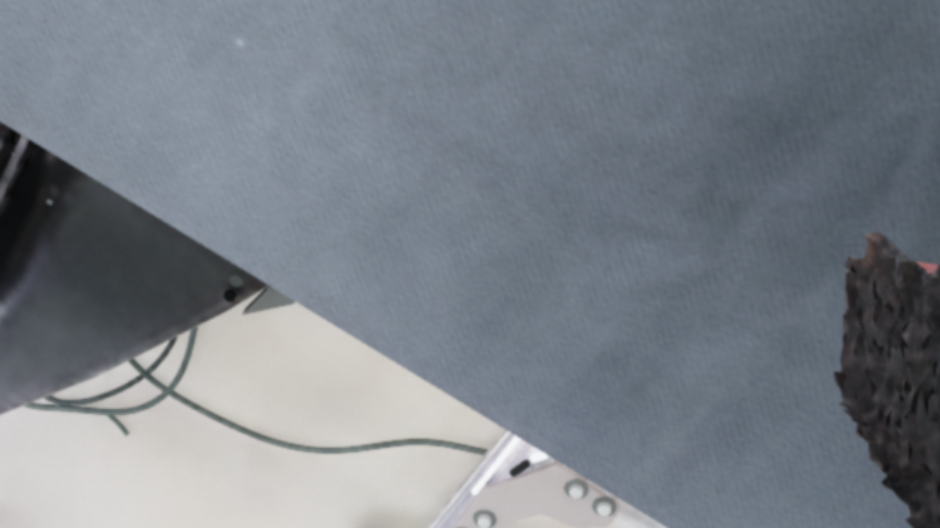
Query: How far would my fingertips travel in a straight line to get to pixel 842,219?
(A) 102 mm
(B) 161 mm
Result: (B) 161 mm
Query: Would you need to slide right to line up with pixel 548,335?
(A) Yes
(B) No
Result: (A) Yes
Query: What's the z-distance of pixel 272,66 from the camera?
(A) 54 mm
(B) 115 mm
(C) 244 mm
(D) 26 mm
Result: (C) 244 mm
Query: Estimate the left/right move needed to align the gripper with pixel 272,66. Give it in mm.
Result: 10 mm to the left
